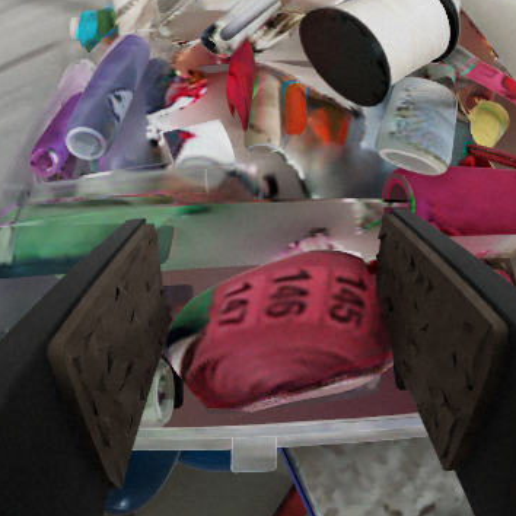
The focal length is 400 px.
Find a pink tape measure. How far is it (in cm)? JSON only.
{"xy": [283, 354], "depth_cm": 7.1}
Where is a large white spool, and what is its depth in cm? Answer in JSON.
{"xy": [363, 29], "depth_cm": 7.3}
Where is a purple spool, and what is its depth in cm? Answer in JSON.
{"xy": [121, 73], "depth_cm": 8.9}
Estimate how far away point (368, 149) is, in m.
0.100
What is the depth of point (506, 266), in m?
0.123
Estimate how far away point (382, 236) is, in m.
0.077
